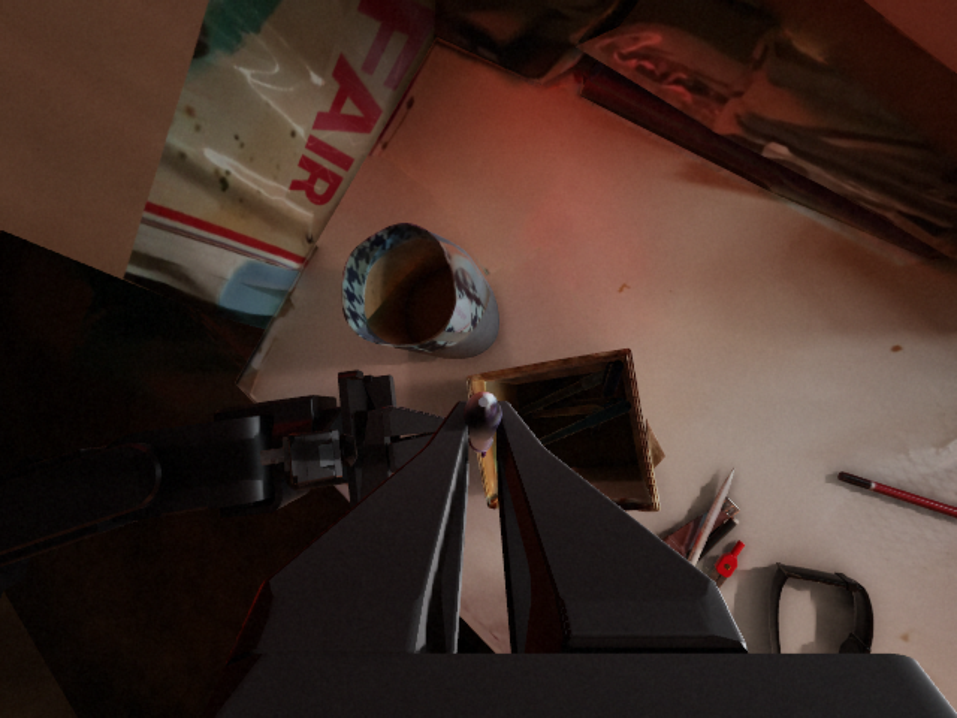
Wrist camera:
I need to know whether the houndstooth cylinder is less than 70 cm from the hand's fingertips. (yes/no)
Yes.
How big is the gap between the gripper tips and the white pointed stick located at (705, 530)? No need to be exact.
~38 cm.
How far do the fingertips need to slide left or right to match up with the black wristwatch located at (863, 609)? No need to be exact.
Right 33 cm.
If we only count the gripper's forward direction, how far is the black wristwatch from the fingertips? No need to be exact.
~9 cm.
